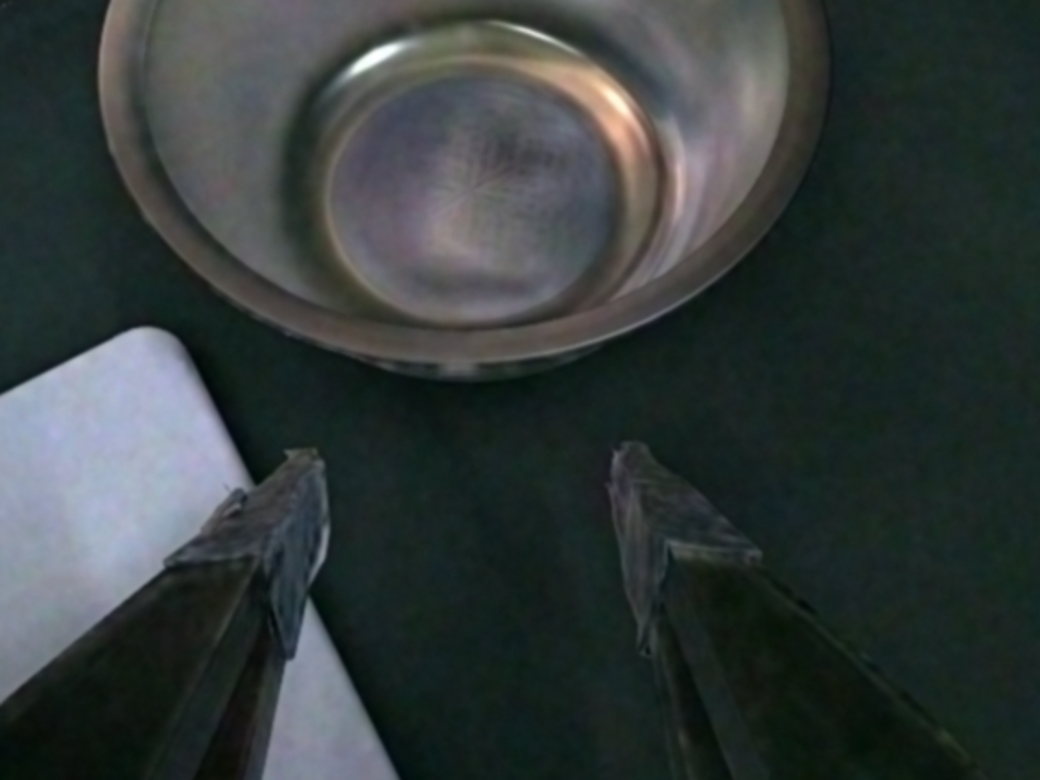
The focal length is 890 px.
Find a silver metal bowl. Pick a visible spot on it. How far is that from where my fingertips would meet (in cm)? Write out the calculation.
Where the fingertips would meet: pixel (466, 461), depth ≈ 14.1 cm
Silver metal bowl: pixel (307, 130), depth ≈ 19.9 cm
Forward = object depth - fingertip depth = 19.9 - 14.1 = 5.8 cm
Right of the fingertips ≈ -3.7 cm
Down from the fingertips ≈ -6.9 cm
Straight-line distance = sqrt(forward^2 + right^2 + down^2) = sqrt(5.8^2 + (-3.7)^2 + (-6.9)^2) = 9.7 cm
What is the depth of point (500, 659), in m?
0.16
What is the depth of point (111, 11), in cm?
15.0
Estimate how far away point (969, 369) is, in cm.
18.2
